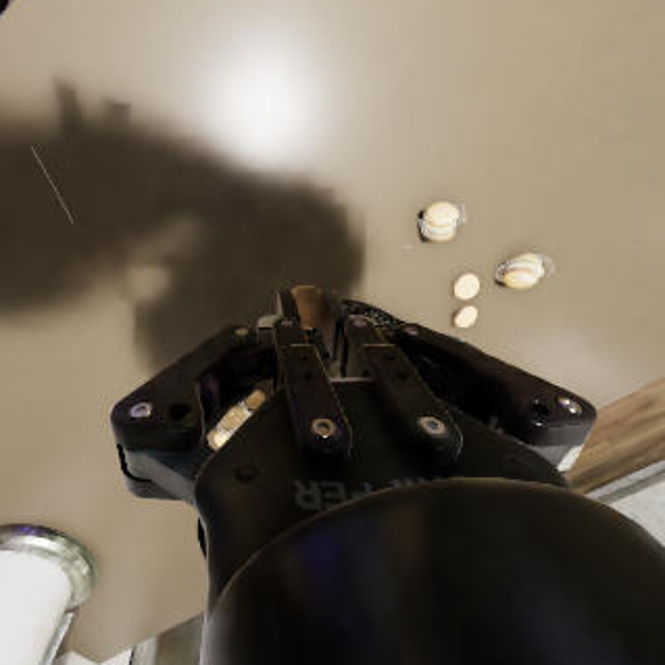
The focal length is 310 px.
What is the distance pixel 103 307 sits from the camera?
0.257 metres

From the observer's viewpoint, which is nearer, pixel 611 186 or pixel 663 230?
pixel 611 186

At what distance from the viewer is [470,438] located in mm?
92

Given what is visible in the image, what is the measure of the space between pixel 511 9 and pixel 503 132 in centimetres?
8.3

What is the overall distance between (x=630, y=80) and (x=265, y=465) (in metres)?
0.401

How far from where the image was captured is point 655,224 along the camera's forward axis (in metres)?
0.360

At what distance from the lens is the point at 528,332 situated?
389mm

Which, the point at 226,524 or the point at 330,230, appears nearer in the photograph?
the point at 226,524

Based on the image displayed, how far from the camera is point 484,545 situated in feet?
0.134

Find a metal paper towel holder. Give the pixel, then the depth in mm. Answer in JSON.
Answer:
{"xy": [44, 538], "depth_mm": 362}

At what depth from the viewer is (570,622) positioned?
3.6 centimetres

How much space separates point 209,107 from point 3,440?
16.87 inches

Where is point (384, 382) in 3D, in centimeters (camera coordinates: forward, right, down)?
(9.7, 1.0, 1.1)

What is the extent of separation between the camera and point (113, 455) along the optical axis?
341 millimetres

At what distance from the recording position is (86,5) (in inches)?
6.06

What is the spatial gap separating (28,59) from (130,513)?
0.498 meters

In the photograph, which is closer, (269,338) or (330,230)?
(269,338)

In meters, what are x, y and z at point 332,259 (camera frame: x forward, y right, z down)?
(0.295, -0.012, -0.076)
